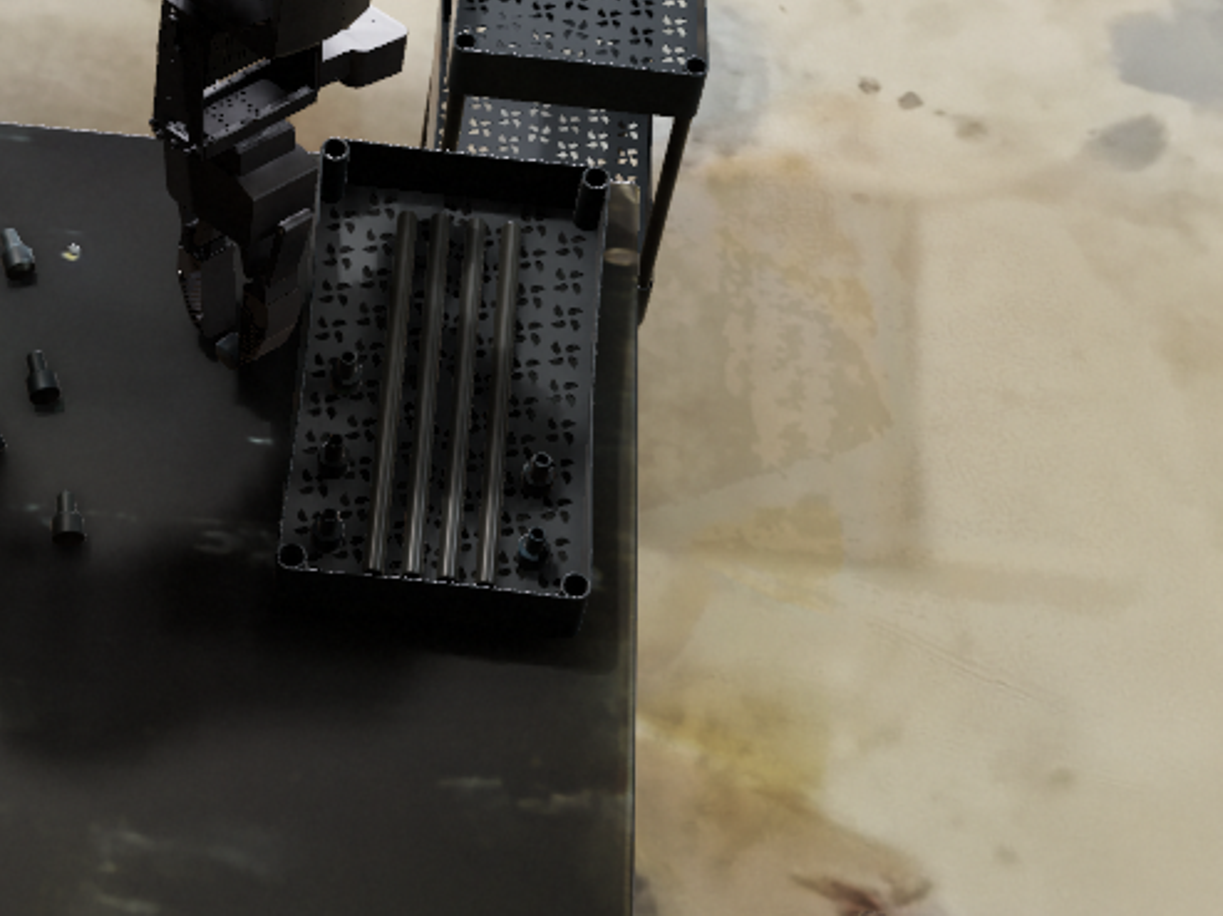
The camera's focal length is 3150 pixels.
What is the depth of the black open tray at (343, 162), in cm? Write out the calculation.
Real size ≈ 19.7 cm
Edges: (295, 371), (592, 404)
Apparent size = √((592 − 295)² + (404 − 371)²) = 299 px
Depth = focal length × real size / apparent size = 3150 × 19.7 / 299 = 207.5 cm
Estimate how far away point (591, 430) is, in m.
1.925
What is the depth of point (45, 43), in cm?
307.6
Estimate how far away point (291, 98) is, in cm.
186.6
